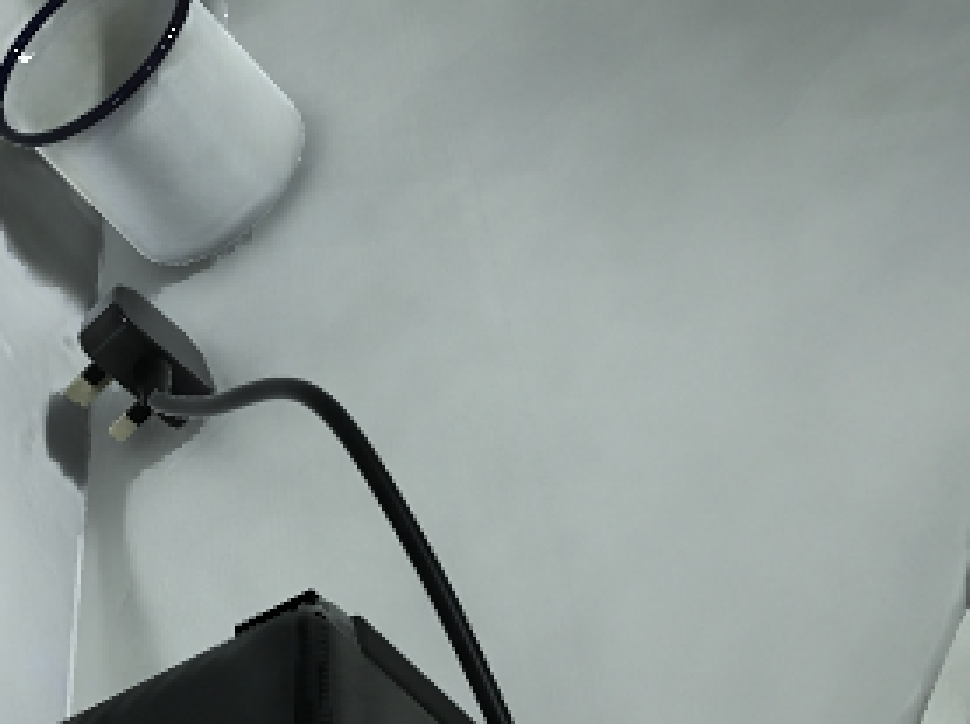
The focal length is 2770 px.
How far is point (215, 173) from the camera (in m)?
1.01
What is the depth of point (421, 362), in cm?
93.0
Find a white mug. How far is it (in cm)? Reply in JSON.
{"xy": [162, 162], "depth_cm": 100.5}
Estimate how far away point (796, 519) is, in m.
0.79
